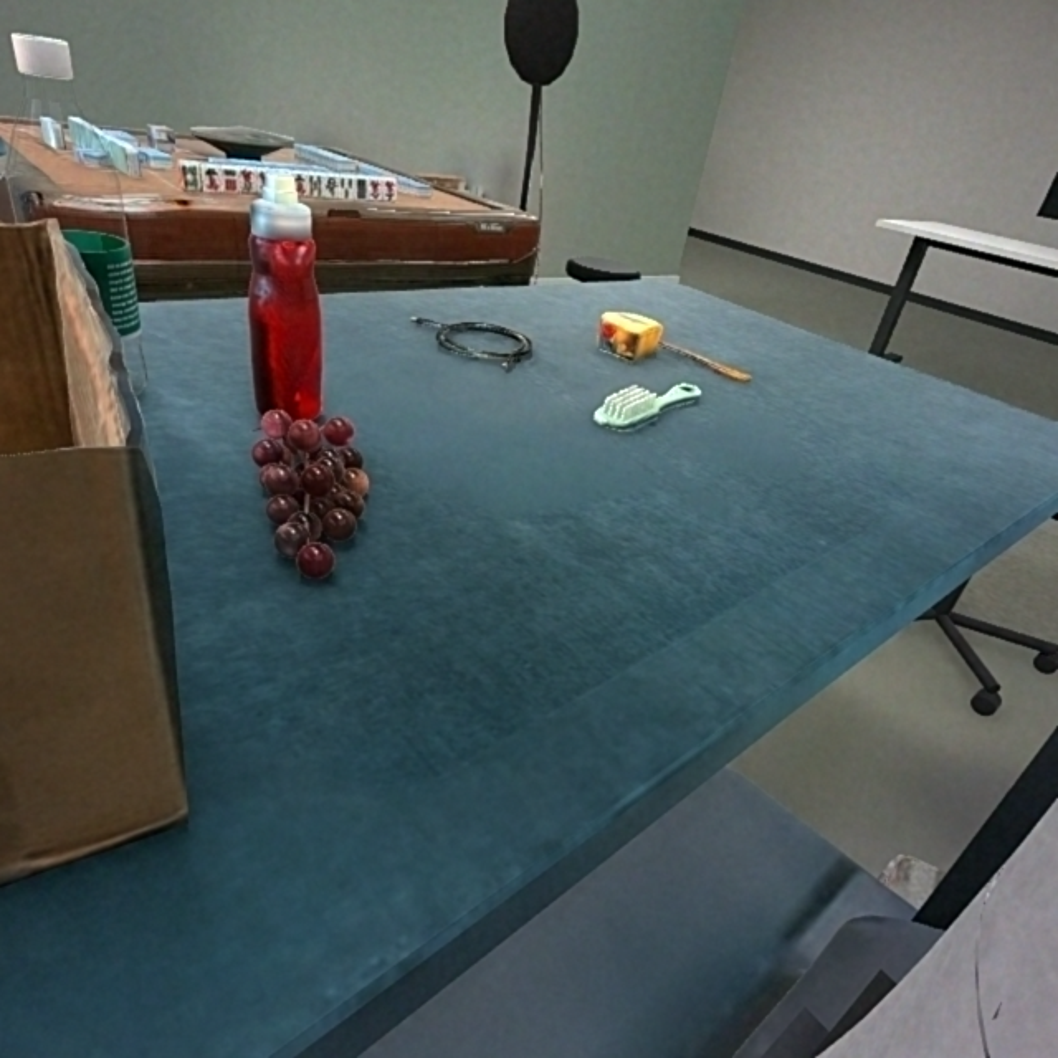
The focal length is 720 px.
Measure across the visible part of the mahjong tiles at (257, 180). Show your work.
True size ~ 43.0 cm
Opposite edges: (178, 175), (396, 191)
Size in the image = sqrt((396 - 178)**2 + (191 - 175)**2) = 219 px
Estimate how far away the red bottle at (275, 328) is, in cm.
50.0
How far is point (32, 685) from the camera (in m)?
0.199
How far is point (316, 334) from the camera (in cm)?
52.8
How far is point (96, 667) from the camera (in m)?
0.206
